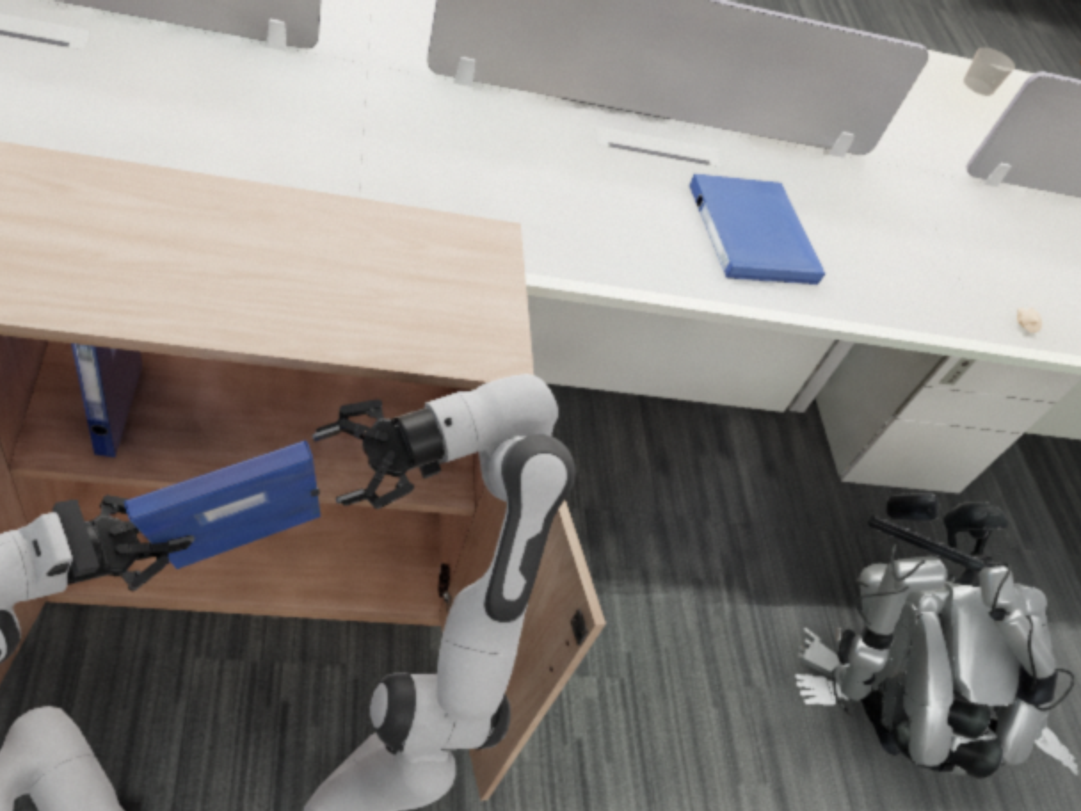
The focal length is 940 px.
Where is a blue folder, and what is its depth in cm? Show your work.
Position in the image: (255, 498)
Opposite edges: (145, 537), (316, 479)
Size in the image = sqrt((316 - 145)^2 + (537 - 479)^2) = 181 px
Physical size ≈ 23.2 cm
Depth = focal length * physical size / size in the image = 940 * 23.2 / 181 = 120.5 cm
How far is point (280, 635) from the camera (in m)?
2.159
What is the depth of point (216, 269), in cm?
153.3
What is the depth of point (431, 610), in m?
2.231
